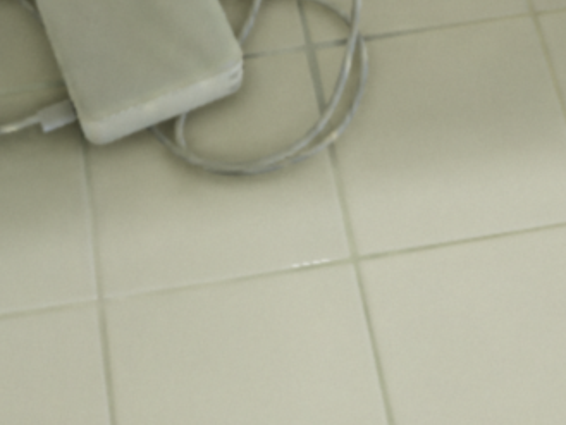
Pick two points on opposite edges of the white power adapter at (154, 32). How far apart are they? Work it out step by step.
True size ≈ 7.7 cm
Endpoints: (60, 68), (221, 8)
Size in pixels = √((221 − 60)² + (68 − 8)²) = 172 px
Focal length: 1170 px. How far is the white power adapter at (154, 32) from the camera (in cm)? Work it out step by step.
Depth = focal length × true size ÷ size in pixels = 1170 × 7.7 ÷ 172 = 52.4 cm
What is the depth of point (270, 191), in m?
0.526
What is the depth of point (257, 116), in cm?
54.4
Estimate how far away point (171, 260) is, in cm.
51.0
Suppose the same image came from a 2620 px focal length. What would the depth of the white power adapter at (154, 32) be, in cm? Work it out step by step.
Depth = focal length × true size ÷ size in pixels = 2620 × 7.7 ÷ 172 = 117.3 cm
